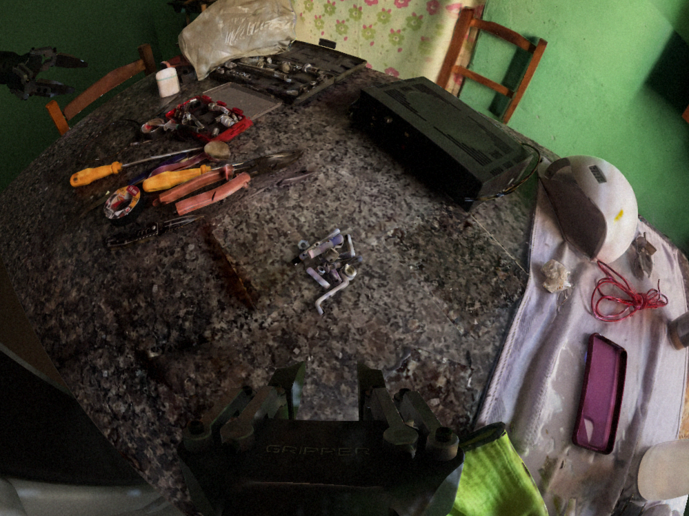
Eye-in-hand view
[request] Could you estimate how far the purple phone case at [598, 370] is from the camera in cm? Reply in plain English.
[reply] The purple phone case at [598, 370] sits about 30.8 cm away.
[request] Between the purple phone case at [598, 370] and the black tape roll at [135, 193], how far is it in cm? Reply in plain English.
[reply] I get 68.9 cm.
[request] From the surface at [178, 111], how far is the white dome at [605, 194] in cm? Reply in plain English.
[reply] Roughly 74.5 cm.
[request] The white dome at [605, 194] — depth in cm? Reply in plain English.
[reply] It's 35.6 cm away.
